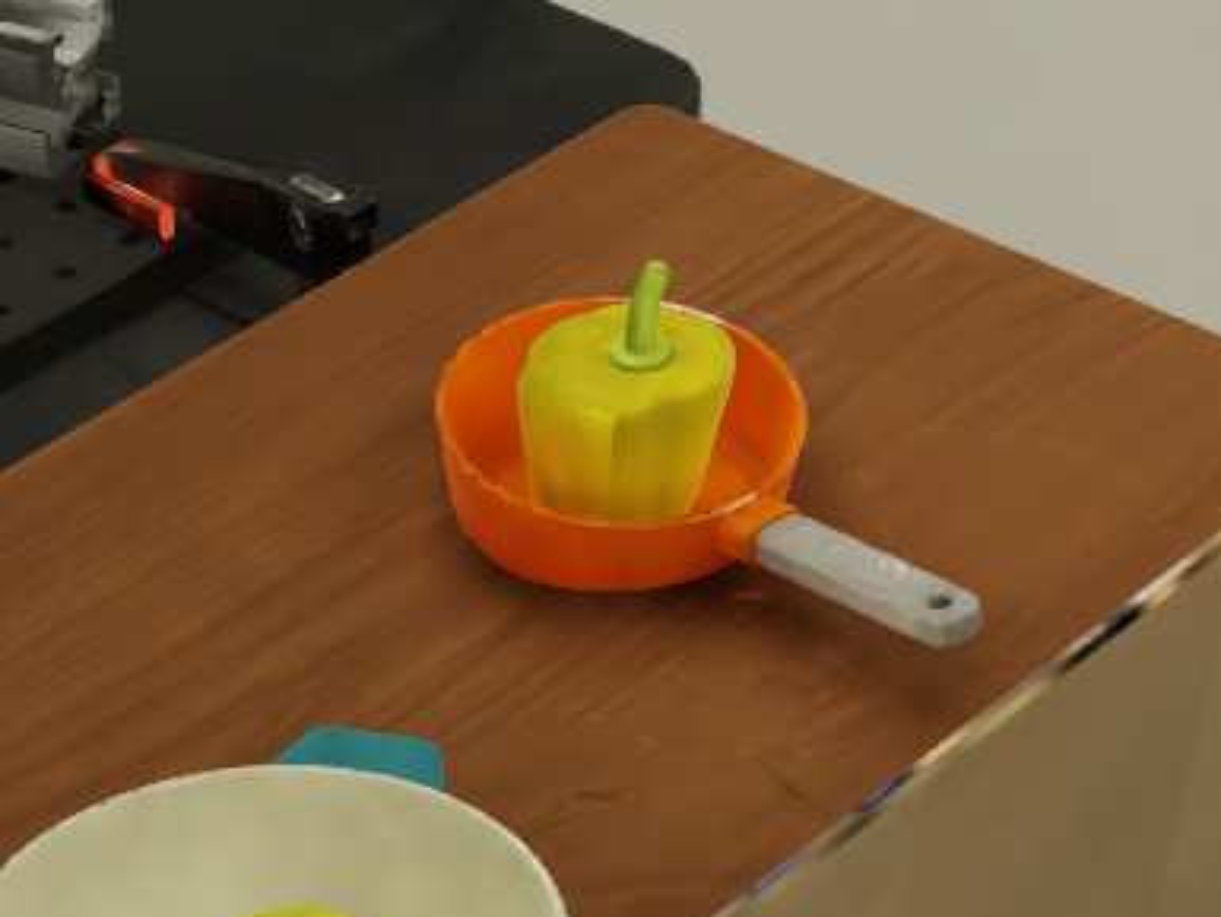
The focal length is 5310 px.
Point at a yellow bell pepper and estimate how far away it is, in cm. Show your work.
Position in the image: (632, 426)
Edge pixels: (527, 362), (719, 419)
Apparent size = √((719 − 527)² + (419 − 362)²) = 200 px
Real size ≈ 4.6 cm
Distance from the camera = focal length × real size / apparent size = 5310 × 4.6 / 200 = 122.1 cm
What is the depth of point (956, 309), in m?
1.352
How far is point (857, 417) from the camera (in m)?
1.311
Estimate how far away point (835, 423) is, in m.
1.308
